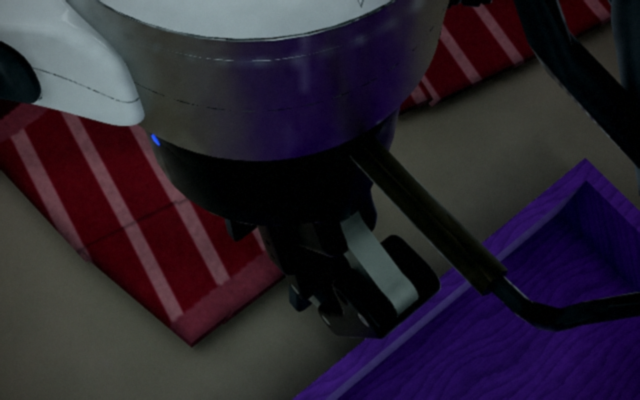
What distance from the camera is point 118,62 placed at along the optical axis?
15.2 cm

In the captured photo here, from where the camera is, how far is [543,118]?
0.415 meters

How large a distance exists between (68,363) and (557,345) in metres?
0.219

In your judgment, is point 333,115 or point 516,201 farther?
point 516,201

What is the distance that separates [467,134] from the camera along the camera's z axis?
0.409 meters

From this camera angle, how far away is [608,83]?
0.086 metres

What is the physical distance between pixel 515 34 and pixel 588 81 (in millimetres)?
359

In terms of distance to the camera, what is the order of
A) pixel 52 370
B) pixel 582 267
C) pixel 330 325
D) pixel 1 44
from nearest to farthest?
pixel 1 44 < pixel 330 325 < pixel 52 370 < pixel 582 267

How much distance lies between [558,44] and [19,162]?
0.343 m

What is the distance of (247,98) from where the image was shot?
152 mm

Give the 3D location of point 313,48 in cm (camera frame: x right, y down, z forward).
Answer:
(-0.1, -2.6, 14.0)

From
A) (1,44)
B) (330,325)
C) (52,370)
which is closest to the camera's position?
(1,44)

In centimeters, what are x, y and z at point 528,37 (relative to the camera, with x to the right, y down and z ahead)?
(2.4, -1.8, 9.1)

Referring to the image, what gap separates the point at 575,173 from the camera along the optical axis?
355mm

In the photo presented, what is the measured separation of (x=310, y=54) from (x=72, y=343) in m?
0.258

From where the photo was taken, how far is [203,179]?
8.20 inches

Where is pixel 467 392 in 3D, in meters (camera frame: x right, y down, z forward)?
(0.065, 0.085, 0.354)

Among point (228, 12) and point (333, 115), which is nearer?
point (228, 12)

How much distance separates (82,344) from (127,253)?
0.045 meters

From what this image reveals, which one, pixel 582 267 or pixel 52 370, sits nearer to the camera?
pixel 52 370

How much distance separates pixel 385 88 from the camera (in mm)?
167

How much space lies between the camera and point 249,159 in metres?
0.175

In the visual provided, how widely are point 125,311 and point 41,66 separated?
21.8 cm
